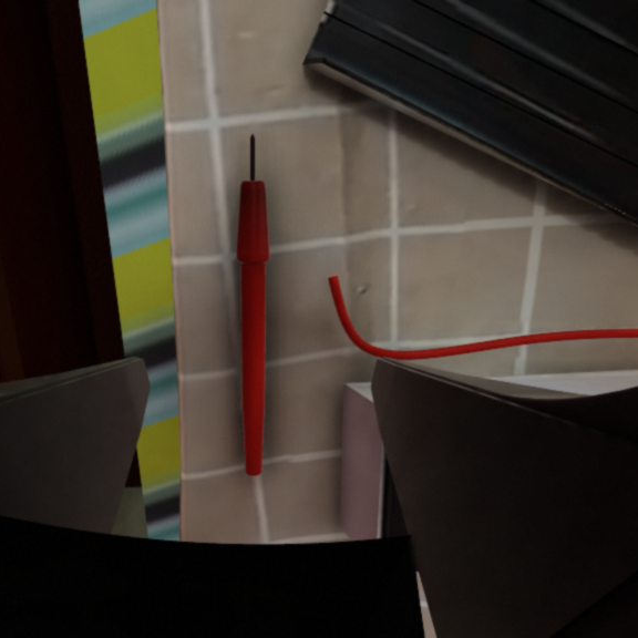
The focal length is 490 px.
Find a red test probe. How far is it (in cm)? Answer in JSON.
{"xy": [255, 215], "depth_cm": 14.2}
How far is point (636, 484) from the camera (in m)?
0.043
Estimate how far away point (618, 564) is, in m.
0.045
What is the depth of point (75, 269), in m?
0.547
